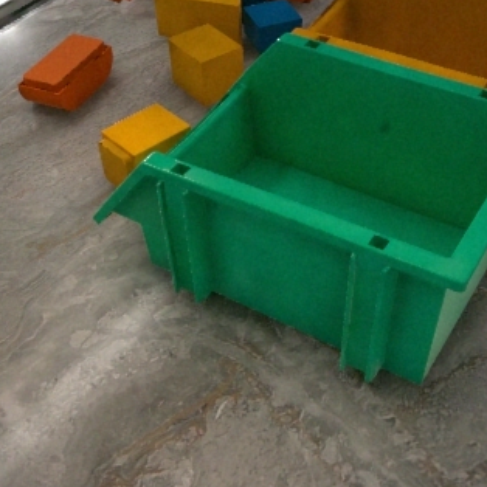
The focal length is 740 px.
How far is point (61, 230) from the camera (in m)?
0.40
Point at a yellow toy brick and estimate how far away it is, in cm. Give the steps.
Pixel: (214, 65)
Opposite edges: (180, 88), (223, 34)
Size in pixels = √((223 - 180)² + (88 - 34)²) = 69 px
Actual size ≈ 4.4 cm
Distance from the camera = focal length × actual size / size in pixels = 740 × 4.4 / 69 = 47.2 cm
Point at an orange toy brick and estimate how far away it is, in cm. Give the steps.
Pixel: (89, 58)
Opposite edges: (38, 103), (102, 40)
Size in pixels = √((102 - 38)² + (103 - 40)²) = 90 px
Actual size ≈ 6.2 cm
Distance from the camera = focal length × actual size / size in pixels = 740 × 6.2 / 90 = 51.0 cm
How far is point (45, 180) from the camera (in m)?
0.43
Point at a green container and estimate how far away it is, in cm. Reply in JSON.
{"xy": [314, 176], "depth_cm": 41.6}
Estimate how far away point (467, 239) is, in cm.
27.0
